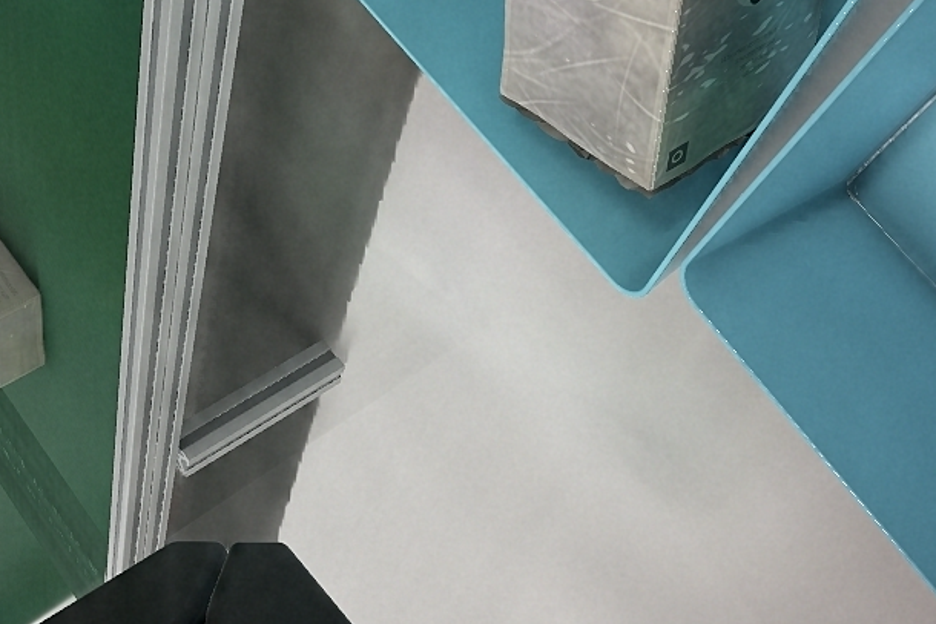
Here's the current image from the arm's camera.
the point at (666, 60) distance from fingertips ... 41.4 cm.
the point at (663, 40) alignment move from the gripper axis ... Right 11.0 cm, down 6.2 cm.
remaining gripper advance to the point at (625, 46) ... 40.7 cm.
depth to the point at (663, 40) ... 49.0 cm.
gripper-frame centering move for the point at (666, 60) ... Right 11.2 cm, down 6.9 cm.
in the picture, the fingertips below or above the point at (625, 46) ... Below.
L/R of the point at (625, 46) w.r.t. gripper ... Right.
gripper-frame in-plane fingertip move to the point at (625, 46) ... Right 10.0 cm, down 6.8 cm.
